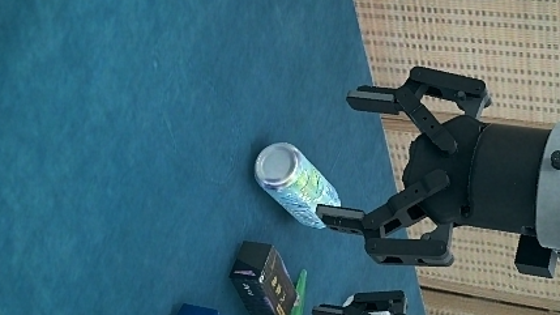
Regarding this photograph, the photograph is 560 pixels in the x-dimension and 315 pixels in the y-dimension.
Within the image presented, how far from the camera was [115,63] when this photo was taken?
1.070 meters

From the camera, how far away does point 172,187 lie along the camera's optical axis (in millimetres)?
1189

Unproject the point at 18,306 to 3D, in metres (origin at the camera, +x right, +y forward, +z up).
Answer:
(-0.210, 0.982, -0.120)

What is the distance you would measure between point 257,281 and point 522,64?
2.343 feet

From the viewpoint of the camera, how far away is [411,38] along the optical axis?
6.185 feet

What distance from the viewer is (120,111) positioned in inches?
42.79

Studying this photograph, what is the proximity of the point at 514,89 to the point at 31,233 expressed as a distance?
1.083 m

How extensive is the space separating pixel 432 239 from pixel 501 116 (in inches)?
44.91

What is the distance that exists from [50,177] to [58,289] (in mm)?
99

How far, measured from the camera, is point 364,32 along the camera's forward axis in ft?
6.270

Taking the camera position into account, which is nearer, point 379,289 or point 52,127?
point 52,127

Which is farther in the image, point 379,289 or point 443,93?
point 379,289

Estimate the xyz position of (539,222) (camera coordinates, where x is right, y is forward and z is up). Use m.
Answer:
(0.173, 0.822, -0.044)

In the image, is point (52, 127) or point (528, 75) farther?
point (528, 75)

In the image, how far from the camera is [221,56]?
1.248 meters

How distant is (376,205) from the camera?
1.725m

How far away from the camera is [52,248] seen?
1.016m
